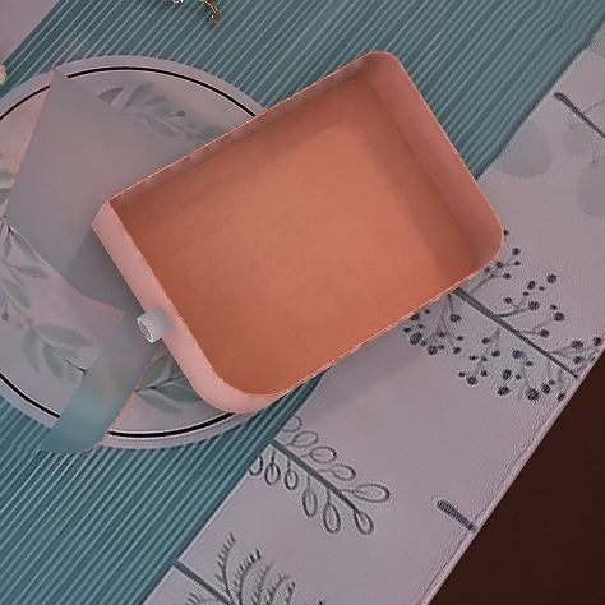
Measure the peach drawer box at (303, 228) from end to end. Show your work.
Physical size ≈ 20.3 cm
Endpoints: (141, 330), (449, 139)
Size in pixels = √((449 - 141)² + (330 - 139)²) = 362 px
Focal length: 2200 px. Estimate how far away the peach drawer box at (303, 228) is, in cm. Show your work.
Distance = focal length × physical size / size in pixels = 2200 × 20.3 / 362 = 123.4 cm
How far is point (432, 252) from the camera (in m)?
1.234
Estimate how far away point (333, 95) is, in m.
1.237
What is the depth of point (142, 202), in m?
1.192
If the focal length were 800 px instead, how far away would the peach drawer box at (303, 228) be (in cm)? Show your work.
Distance = focal length × physical size / size in pixels = 800 × 20.3 / 362 = 44.9 cm
